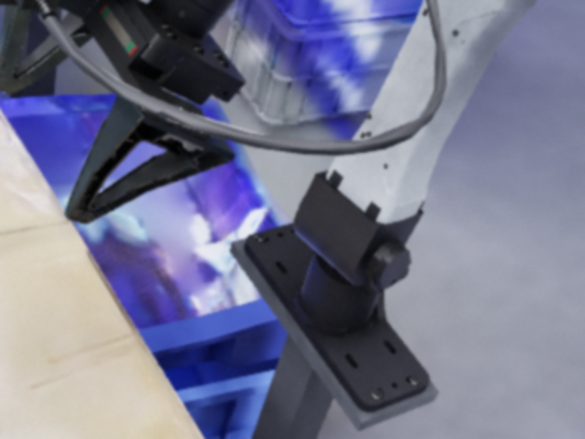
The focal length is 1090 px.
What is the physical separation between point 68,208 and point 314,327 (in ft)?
1.349

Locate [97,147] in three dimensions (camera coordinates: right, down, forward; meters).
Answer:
(-0.089, -0.033, 0.495)

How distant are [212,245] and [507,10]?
740 mm

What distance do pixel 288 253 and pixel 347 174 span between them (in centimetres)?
17.5

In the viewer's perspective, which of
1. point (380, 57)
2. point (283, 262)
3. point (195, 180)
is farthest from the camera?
point (380, 57)

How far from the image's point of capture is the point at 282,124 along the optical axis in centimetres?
237.5

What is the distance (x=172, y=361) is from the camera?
1.222 m

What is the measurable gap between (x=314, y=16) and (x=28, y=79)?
1.640 m

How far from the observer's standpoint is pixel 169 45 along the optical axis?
18.79 inches

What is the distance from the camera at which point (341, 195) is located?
805 mm

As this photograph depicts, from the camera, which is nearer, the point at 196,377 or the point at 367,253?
the point at 367,253

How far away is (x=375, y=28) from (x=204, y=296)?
109.7 centimetres

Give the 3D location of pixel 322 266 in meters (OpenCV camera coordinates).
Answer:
(0.024, 0.037, 0.872)

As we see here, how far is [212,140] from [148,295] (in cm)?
81.6

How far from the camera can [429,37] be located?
0.738 metres

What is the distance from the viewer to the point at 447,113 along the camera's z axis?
76.7 centimetres

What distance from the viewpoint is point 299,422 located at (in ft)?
3.271

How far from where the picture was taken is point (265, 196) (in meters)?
1.328

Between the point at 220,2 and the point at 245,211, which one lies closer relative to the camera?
the point at 220,2

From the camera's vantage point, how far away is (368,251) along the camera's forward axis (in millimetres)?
806

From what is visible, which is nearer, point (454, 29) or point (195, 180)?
point (454, 29)

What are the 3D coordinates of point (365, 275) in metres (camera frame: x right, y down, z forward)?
(0.056, 0.043, 0.833)

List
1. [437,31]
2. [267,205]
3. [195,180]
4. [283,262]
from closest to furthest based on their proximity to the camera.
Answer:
[437,31], [283,262], [267,205], [195,180]
